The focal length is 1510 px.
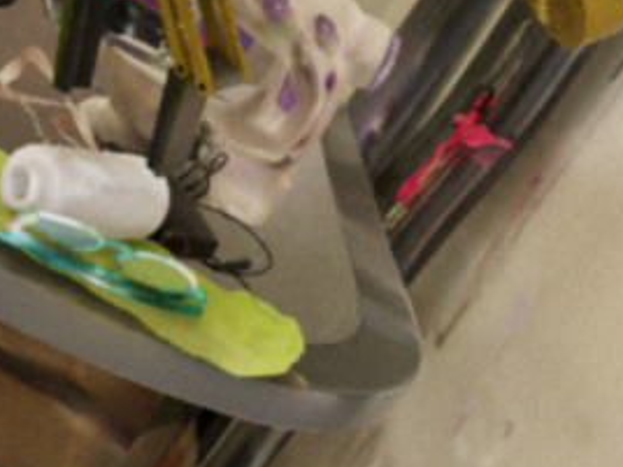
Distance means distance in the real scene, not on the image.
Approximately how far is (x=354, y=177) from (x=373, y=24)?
0.39 m

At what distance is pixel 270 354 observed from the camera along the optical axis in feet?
2.96

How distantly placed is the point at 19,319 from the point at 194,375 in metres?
0.11

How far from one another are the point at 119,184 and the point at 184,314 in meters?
0.09

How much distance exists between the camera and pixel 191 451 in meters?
1.79

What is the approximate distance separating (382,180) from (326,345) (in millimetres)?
617

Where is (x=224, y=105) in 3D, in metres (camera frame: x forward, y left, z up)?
(1.161, 0.067, 0.098)

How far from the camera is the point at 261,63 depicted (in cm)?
157.5

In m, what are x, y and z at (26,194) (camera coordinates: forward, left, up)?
(0.877, 0.168, 0.023)

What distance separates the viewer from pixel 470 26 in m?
1.91

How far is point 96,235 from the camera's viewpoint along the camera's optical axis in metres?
0.85

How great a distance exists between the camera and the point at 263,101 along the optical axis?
1132 millimetres

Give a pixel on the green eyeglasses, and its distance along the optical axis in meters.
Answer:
(54, 226), 0.852 meters

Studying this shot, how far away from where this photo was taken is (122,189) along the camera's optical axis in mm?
900

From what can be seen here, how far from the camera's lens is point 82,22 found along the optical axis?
34.41 inches
